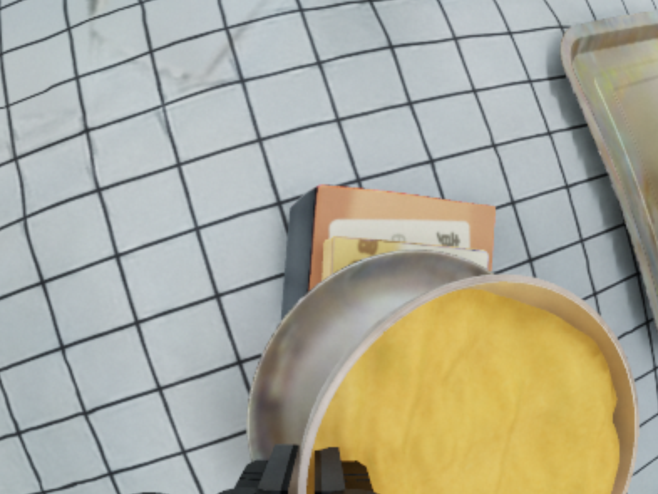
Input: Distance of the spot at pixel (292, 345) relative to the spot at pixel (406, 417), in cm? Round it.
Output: 7 cm
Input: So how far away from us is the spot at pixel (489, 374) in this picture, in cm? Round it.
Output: 14 cm
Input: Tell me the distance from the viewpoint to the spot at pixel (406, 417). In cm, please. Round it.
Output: 13 cm
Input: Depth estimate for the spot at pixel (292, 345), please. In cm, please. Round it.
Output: 19 cm
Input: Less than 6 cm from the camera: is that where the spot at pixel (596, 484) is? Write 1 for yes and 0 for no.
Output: 0
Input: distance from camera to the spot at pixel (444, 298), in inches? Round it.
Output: 5 in
